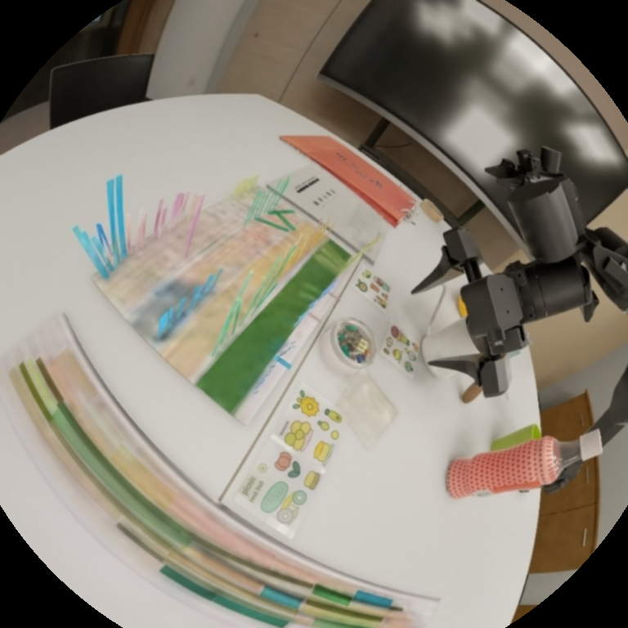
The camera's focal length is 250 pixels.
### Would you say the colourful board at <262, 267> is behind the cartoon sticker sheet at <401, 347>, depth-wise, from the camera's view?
nope

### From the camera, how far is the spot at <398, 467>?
The depth of the spot at <398, 467> is 0.257 m.

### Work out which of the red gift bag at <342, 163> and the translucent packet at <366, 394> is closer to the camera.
Between the red gift bag at <342, 163> and the translucent packet at <366, 394>, the lens is nearest to the translucent packet.

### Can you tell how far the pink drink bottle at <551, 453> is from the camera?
The distance between the camera and the pink drink bottle at <551, 453> comes out to 0.165 m.

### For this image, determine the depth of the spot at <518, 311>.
Along the camera's viewing axis, the spot at <518, 311> is 0.180 m out.

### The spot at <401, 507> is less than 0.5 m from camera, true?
yep

